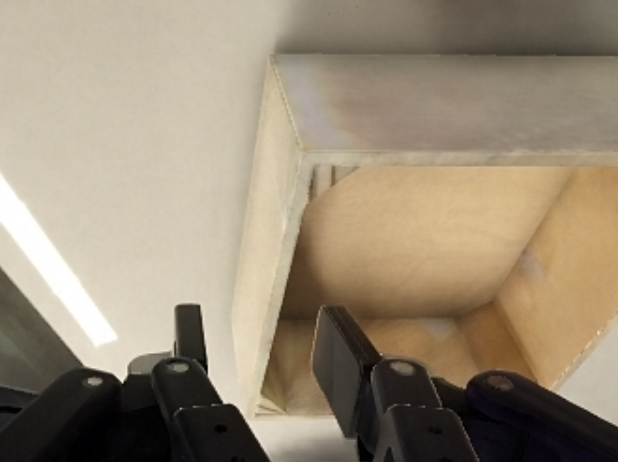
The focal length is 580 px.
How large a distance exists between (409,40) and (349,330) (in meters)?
0.115

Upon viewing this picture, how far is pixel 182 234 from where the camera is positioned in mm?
255

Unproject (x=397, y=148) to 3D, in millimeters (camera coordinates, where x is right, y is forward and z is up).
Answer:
(22, 177, 21)

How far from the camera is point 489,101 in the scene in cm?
20.8

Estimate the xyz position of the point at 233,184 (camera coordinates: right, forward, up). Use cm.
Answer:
(-3.2, 24.6, 1.8)

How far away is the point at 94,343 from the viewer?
0.936 ft

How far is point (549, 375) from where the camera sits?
0.270 meters

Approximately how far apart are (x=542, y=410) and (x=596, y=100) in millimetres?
127

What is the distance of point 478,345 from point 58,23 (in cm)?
23.1

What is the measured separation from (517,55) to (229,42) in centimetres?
10.1

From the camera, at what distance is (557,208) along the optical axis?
0.913 ft

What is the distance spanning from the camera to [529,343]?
11.22 inches

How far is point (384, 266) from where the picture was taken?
0.935 ft

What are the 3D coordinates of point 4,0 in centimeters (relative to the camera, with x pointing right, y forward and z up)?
(-9.6, 18.4, 7.3)

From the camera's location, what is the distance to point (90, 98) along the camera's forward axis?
0.210m

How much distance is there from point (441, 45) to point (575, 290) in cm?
11.0

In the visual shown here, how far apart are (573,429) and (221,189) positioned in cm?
16.3

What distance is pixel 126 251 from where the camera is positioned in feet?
0.833
